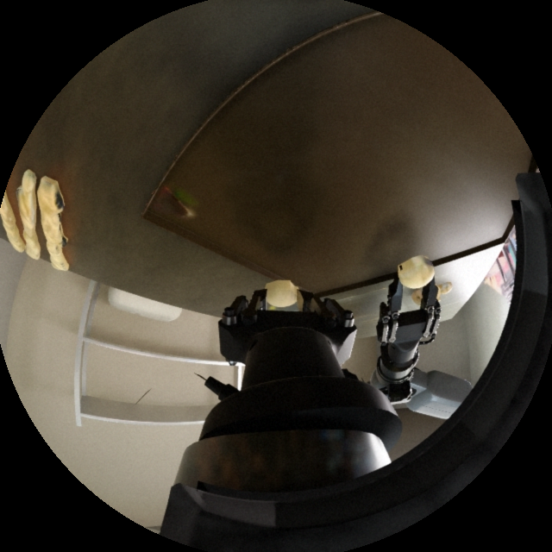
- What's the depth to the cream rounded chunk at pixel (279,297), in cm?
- 21.1cm
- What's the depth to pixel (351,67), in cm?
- 6.6cm
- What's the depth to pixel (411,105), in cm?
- 7.9cm
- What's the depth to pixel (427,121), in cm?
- 8.6cm
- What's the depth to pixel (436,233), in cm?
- 21.5cm
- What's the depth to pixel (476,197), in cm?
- 13.7cm
